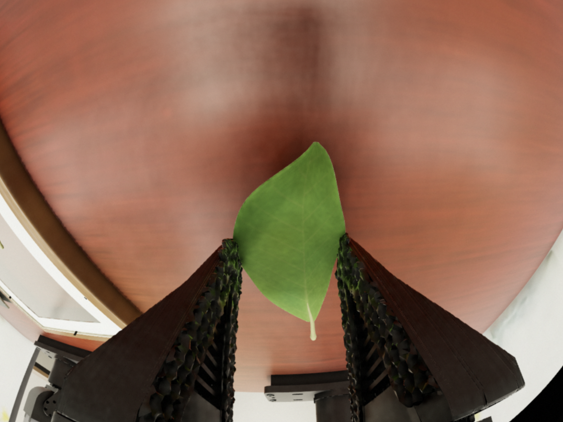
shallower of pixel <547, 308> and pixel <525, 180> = Pixel <525, 180>
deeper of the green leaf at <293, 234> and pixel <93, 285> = Pixel <93, 285>
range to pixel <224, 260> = 0.08 m
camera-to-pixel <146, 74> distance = 0.09 m
